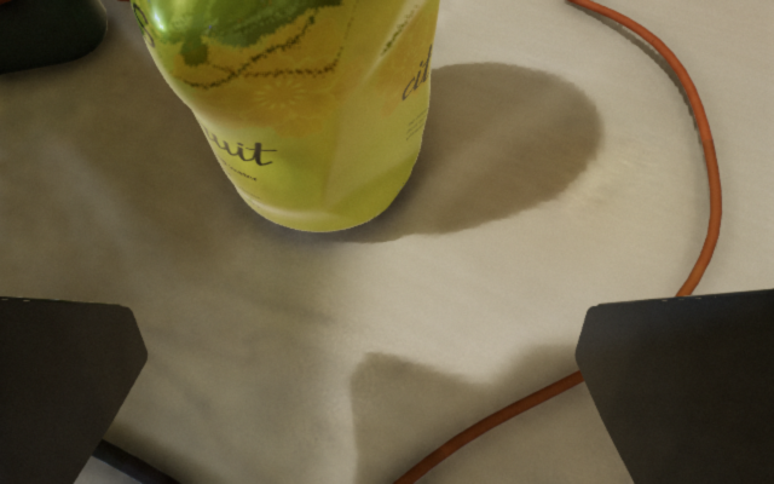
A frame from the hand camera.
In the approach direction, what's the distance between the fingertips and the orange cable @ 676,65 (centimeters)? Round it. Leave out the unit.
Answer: 13
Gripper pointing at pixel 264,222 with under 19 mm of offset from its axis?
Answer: No.
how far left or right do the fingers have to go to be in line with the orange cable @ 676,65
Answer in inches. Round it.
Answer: right by 4
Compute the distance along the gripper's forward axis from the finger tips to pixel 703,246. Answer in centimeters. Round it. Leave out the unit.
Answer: 7
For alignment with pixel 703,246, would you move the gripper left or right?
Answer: right
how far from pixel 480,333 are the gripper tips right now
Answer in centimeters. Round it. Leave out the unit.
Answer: 7
